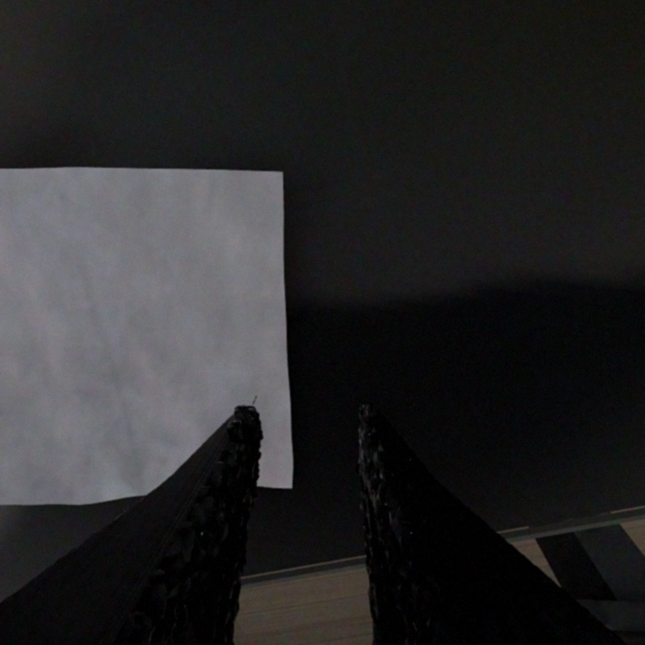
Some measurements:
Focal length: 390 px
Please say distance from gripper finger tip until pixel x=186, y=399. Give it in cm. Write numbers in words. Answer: Five centimetres.
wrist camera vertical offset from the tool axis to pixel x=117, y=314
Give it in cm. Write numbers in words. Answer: Two centimetres up.
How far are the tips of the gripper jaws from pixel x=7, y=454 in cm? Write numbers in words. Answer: Eleven centimetres.
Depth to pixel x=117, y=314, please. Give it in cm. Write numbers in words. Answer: Eleven centimetres.
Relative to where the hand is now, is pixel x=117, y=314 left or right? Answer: Left.
